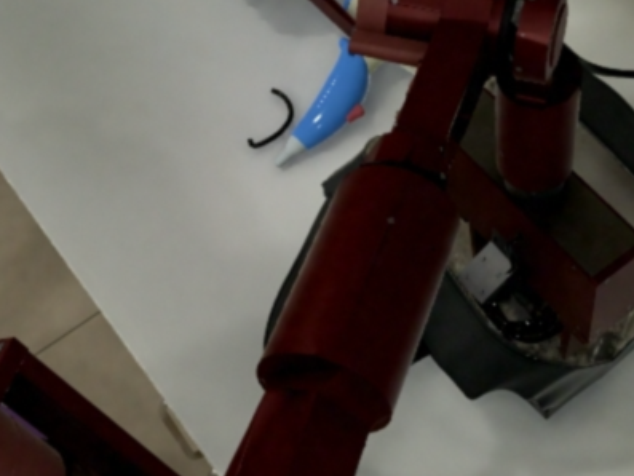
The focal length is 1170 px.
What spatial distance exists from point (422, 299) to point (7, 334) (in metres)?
1.61

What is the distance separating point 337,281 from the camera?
0.48 meters

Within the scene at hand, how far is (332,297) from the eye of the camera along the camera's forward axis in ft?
1.56

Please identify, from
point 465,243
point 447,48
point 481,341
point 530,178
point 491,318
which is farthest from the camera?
point 465,243

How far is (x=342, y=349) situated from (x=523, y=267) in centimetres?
33.0

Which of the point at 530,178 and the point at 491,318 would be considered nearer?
the point at 530,178

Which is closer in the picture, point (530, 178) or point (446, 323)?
point (530, 178)

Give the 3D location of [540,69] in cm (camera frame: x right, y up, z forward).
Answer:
(11.3, 8.5, 58.7)

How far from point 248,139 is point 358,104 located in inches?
3.85

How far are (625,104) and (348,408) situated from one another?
416mm

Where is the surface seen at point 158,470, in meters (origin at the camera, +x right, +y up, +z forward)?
(-0.053, -0.078, 0.394)

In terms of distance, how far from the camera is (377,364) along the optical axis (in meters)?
0.46

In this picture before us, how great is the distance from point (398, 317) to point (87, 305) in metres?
1.58

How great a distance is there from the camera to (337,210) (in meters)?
0.51

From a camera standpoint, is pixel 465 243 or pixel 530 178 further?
pixel 465 243

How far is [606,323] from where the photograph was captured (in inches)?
29.07

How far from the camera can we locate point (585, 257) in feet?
2.25

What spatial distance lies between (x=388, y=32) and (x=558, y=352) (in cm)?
35.1

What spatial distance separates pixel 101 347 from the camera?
6.426ft

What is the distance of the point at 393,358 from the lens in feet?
1.55

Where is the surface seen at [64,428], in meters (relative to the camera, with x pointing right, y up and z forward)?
(-0.082, -0.062, 0.382)

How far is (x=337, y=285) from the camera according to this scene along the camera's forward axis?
479 mm

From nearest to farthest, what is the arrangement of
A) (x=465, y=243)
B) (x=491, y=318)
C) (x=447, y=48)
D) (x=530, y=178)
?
(x=447, y=48) < (x=530, y=178) < (x=491, y=318) < (x=465, y=243)
